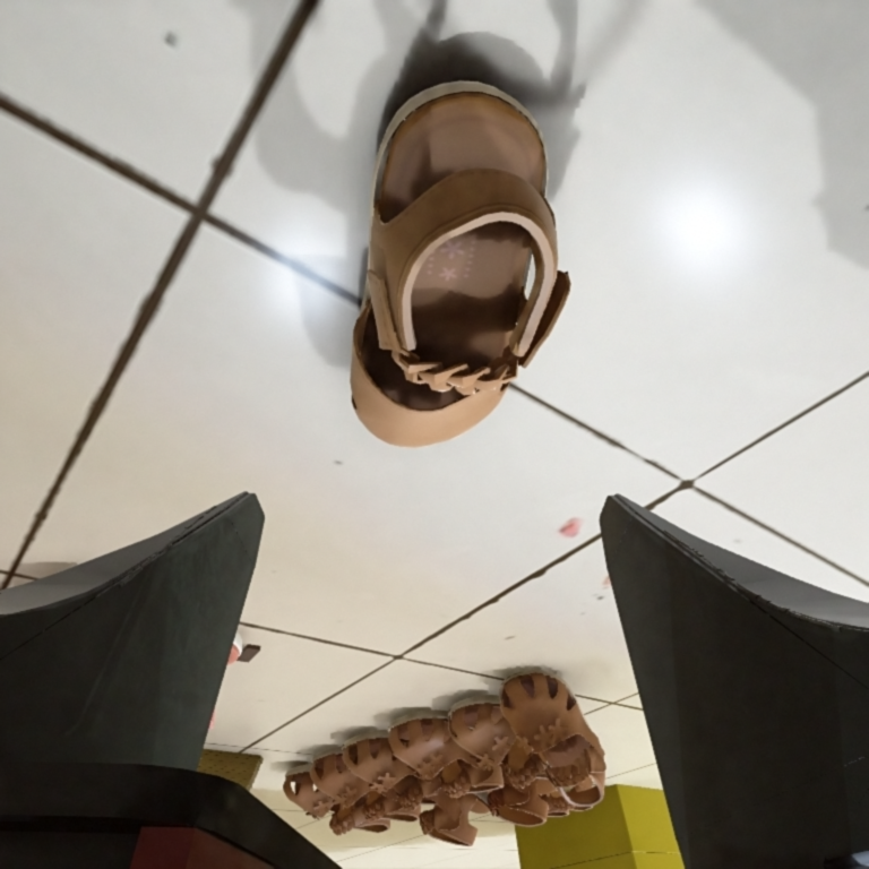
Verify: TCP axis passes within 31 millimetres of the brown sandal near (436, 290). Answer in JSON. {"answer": true}
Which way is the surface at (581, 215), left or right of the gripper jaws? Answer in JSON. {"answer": "right"}
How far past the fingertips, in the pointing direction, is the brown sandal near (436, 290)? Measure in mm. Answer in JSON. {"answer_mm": 105}
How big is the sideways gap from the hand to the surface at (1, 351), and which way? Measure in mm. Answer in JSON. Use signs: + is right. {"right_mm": -183}
